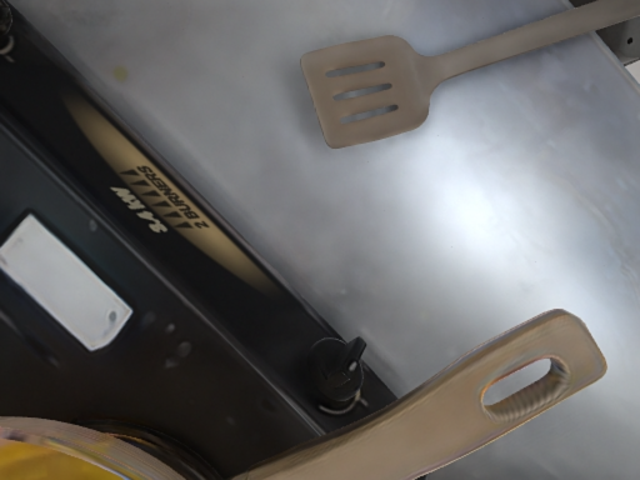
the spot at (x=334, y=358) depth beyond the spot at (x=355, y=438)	15.2 cm
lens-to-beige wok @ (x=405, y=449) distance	22.5 cm
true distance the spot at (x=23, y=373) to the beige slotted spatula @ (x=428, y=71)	36.6 cm
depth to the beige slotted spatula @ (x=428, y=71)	43.2 cm
